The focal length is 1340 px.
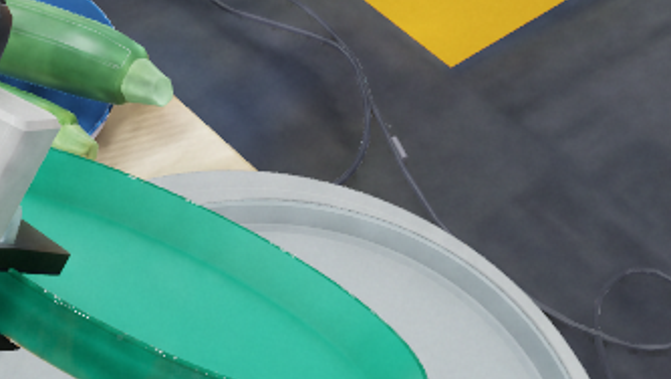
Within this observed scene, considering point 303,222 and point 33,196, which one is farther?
point 303,222

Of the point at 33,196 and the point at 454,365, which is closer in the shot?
the point at 33,196

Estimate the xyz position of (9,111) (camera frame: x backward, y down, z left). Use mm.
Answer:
(-182, -10, 44)

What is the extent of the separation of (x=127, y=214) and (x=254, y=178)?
0.209 metres

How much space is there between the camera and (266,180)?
2.396 ft

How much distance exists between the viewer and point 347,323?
1.666 ft

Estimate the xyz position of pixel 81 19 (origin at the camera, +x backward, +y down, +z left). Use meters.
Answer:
(-0.737, -0.093, 0.139)

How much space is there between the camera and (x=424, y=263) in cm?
71.4

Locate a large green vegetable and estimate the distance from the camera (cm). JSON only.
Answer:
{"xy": [63, 51], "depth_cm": 72.4}

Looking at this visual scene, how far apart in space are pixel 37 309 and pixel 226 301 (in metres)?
0.145

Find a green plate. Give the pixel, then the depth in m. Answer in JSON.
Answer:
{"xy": [178, 325], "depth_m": 0.445}

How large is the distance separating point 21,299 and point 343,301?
6.99 inches

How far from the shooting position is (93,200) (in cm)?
51.8

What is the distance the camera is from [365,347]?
1.627 ft

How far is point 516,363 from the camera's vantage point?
679 millimetres

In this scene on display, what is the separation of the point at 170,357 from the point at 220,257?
0.178 meters

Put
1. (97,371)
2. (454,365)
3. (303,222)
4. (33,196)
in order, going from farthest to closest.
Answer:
(303,222), (454,365), (33,196), (97,371)

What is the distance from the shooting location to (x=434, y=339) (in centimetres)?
68.4

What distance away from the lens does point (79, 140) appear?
682mm
